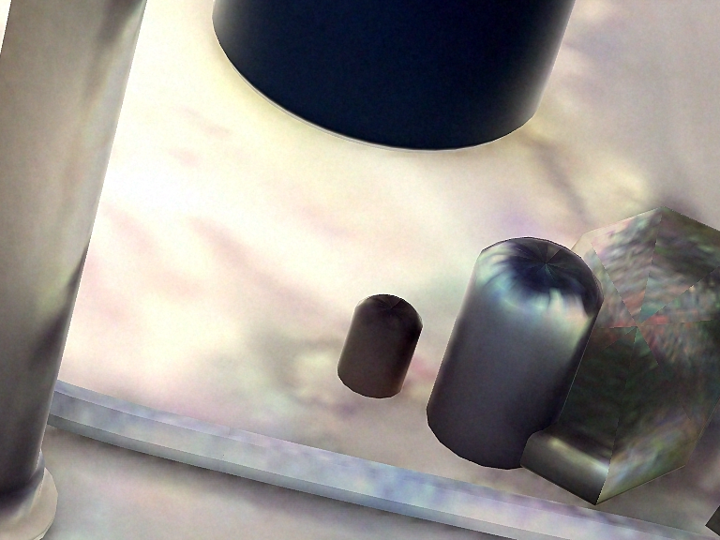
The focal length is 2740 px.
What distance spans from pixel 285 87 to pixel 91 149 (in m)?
0.145

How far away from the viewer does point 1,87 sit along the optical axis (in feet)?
1.180

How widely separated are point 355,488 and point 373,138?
10.1cm

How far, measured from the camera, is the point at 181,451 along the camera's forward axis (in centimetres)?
41.9

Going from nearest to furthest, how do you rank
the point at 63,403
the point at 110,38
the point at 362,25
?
the point at 110,38
the point at 63,403
the point at 362,25

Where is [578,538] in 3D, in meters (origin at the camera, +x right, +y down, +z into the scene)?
(0.034, 0.042, 0.425)

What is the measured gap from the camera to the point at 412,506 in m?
0.422

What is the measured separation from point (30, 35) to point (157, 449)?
90 mm

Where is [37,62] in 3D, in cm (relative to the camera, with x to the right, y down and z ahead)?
(-4.2, -2.7, 35.3)

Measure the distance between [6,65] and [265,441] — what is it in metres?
0.089

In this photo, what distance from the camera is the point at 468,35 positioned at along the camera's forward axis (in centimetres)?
49.3

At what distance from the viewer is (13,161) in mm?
362

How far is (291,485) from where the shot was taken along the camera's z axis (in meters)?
0.422

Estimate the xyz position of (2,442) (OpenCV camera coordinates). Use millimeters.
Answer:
(-51, 24, 390)

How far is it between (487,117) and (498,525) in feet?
0.356

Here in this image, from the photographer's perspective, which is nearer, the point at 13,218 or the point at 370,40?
the point at 13,218

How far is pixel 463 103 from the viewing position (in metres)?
0.503

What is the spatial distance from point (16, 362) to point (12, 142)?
0.117 ft

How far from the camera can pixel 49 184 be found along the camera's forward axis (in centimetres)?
36.3

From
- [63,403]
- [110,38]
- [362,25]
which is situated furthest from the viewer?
[362,25]

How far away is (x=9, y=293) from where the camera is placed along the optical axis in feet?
1.227

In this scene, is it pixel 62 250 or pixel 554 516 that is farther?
pixel 554 516

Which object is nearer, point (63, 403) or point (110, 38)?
point (110, 38)
